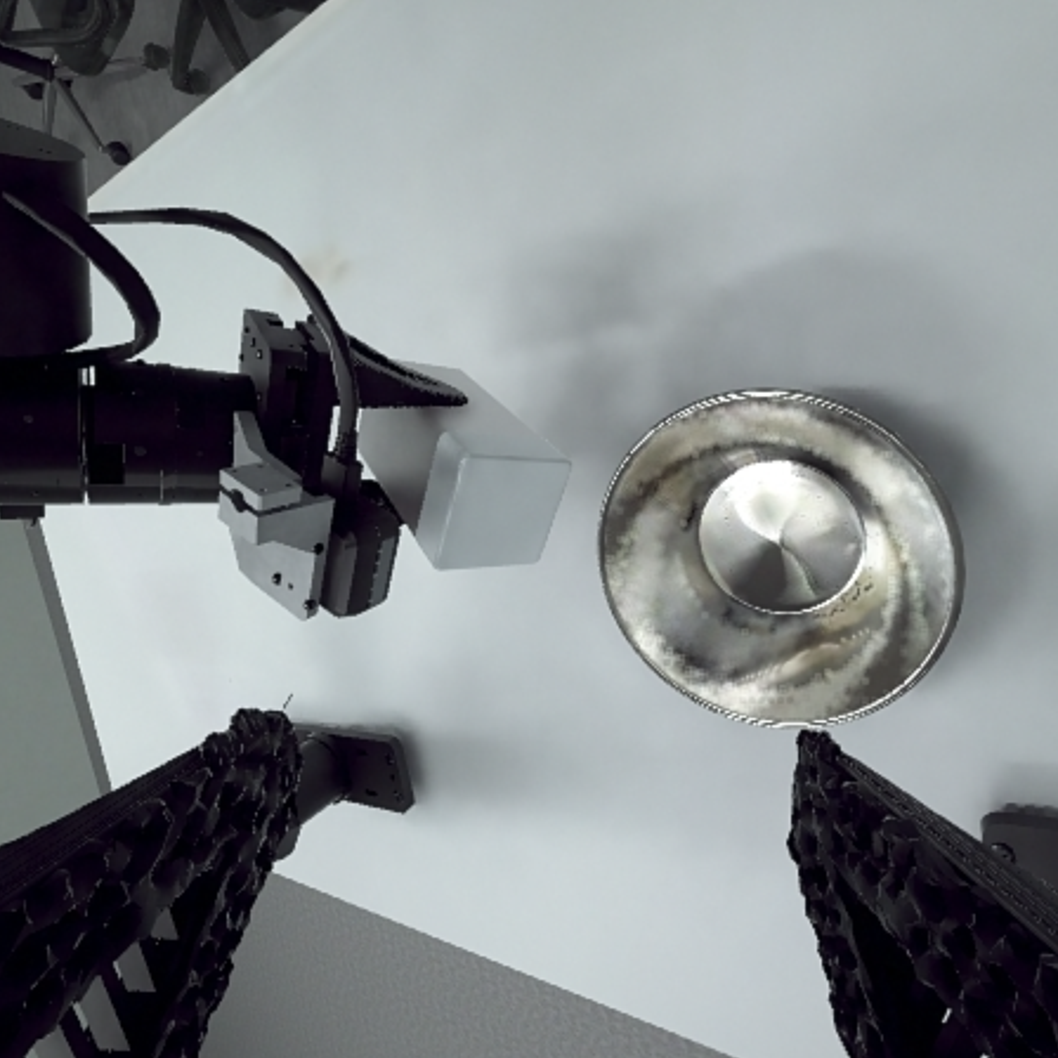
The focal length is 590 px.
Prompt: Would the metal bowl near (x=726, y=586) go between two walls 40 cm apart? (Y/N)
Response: Y

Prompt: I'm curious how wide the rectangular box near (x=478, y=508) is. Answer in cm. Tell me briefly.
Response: Close to 6.1 cm.

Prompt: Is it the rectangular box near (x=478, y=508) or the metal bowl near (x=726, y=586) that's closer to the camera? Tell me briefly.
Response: The rectangular box.

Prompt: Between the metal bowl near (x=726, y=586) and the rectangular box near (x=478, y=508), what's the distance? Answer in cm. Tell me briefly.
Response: Just about 17.9 cm.

